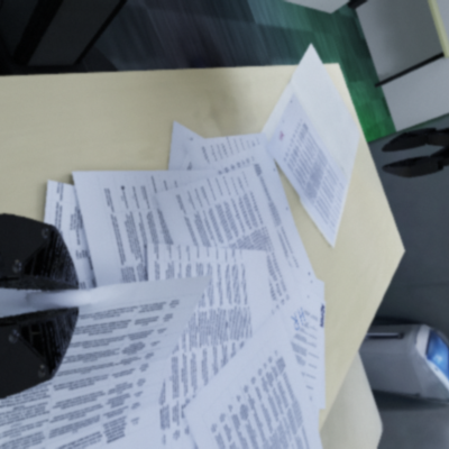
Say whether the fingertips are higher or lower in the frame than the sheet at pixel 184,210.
lower
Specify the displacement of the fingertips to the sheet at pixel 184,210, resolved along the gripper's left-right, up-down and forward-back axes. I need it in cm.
3.9 centimeters to the right, 10.1 centimeters up and 20.2 centimeters forward
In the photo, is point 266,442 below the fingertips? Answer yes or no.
yes
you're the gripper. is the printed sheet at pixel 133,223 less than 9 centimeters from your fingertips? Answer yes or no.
no
